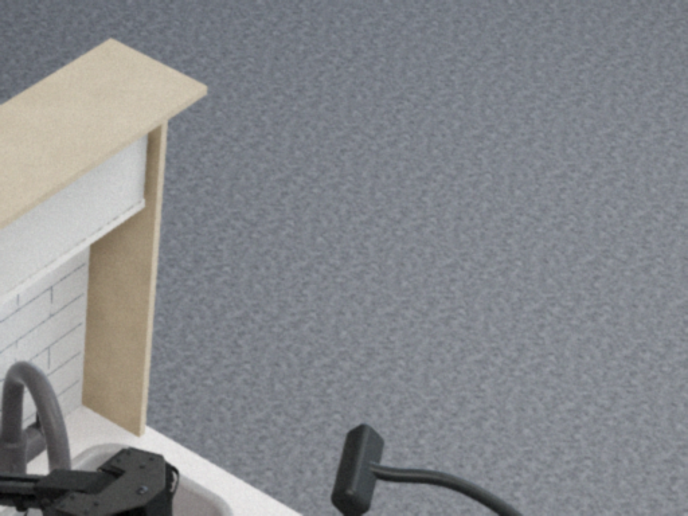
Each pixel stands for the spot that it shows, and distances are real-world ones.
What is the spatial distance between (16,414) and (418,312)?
144.4cm

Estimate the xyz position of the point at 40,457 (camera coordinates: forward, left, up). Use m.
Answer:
(2.512, 0.300, -0.197)

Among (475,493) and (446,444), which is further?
(446,444)

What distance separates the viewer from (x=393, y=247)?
3904 mm

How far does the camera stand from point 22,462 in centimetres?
244.1

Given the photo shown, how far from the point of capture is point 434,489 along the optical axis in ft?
11.42

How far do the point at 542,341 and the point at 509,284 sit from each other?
0.456ft

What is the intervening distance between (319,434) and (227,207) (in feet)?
1.75

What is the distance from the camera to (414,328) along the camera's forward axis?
147.78 inches

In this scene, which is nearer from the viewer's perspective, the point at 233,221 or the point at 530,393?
the point at 530,393

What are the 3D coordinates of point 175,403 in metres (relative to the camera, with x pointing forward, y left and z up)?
(3.566, 0.237, -0.205)

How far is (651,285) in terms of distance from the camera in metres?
3.90

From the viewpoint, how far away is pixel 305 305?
3.77 meters

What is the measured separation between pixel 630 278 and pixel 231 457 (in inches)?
30.09

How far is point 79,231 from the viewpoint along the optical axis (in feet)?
7.56

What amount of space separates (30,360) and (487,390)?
4.296 feet

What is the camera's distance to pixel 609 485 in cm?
352.4

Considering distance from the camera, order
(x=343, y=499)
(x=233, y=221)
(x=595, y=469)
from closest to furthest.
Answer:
(x=343, y=499), (x=595, y=469), (x=233, y=221)

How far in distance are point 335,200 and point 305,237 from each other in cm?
11.0

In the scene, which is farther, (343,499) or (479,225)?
(479,225)

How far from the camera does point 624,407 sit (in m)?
3.66

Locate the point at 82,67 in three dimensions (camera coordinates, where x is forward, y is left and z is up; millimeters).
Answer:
(2289, 235, 171)

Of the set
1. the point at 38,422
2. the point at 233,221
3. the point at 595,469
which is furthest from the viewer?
the point at 233,221
